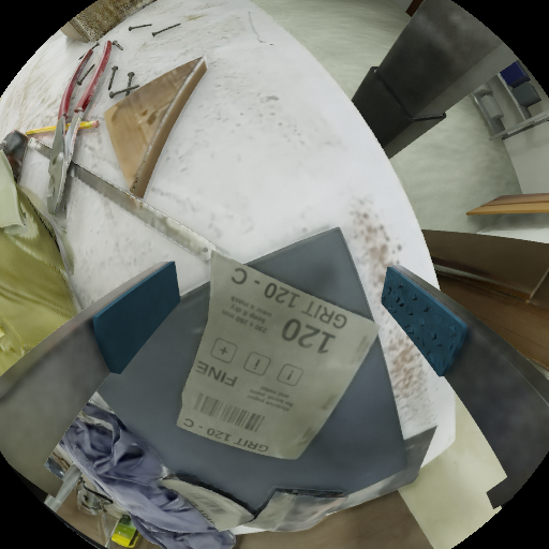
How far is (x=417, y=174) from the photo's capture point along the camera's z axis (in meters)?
1.17

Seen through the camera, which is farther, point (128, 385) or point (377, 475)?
point (377, 475)

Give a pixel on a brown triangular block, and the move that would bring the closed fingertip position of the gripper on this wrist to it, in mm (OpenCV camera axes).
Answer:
(157, 106), offset (-92, -131, 24)

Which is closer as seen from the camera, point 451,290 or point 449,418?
point 449,418

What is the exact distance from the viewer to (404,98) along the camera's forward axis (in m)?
0.26

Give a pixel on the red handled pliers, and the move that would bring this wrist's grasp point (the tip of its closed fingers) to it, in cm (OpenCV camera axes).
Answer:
[61,148], offset (-19.9, -12.0, 2.0)

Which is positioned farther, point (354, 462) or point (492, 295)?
point (492, 295)

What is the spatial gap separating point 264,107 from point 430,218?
1485mm

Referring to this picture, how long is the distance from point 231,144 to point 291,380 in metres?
0.18

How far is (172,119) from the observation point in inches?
5.22

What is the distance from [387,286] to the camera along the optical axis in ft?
0.30

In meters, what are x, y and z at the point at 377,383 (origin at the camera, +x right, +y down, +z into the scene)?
(0.086, 0.091, 0.159)

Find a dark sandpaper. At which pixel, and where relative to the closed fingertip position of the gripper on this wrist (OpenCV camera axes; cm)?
(413, 449), offset (16.2, 20.4, 7.6)

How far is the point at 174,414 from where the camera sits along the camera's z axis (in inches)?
5.94

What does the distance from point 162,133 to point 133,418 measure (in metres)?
0.24

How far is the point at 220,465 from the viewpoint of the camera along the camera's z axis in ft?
0.52

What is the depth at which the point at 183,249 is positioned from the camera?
0.482 feet

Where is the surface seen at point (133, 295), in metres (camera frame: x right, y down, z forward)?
(-0.046, 0.007, 0.063)

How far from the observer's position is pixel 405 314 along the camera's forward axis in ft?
0.24

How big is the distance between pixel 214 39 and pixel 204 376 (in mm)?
318

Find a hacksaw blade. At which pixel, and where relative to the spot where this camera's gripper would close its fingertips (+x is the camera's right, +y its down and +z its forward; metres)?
[143, 211], offset (-0.098, -0.050, 0.044)
